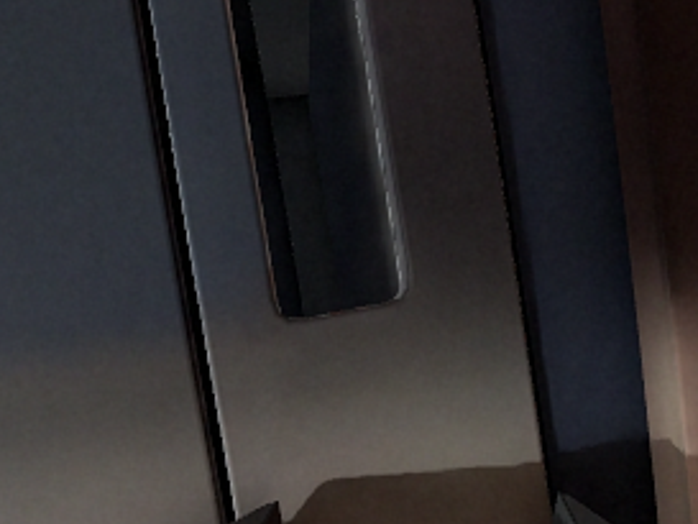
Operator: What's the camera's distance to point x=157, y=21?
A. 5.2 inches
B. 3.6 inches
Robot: A
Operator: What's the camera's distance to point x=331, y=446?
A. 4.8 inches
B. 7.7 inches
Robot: A
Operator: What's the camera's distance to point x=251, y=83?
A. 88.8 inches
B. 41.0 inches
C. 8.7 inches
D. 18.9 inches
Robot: D
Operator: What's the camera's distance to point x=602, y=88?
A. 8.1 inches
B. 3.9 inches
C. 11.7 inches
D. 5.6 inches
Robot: D
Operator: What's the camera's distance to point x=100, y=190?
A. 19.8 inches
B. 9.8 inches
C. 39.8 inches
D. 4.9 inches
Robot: D
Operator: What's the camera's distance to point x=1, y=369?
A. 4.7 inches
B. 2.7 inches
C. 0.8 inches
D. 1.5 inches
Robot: A
